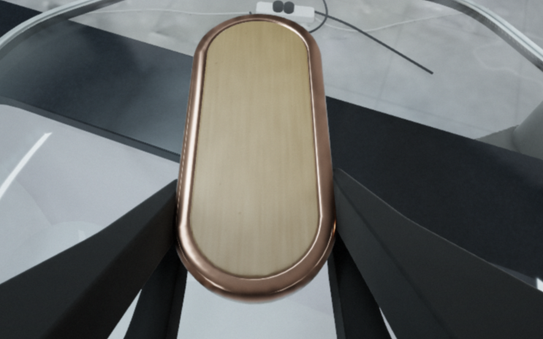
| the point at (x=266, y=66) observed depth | 4 inches |
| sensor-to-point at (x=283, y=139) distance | 4 inches |
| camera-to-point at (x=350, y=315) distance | 3 inches |
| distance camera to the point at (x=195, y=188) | 3 inches |
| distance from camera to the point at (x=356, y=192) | 3 inches |
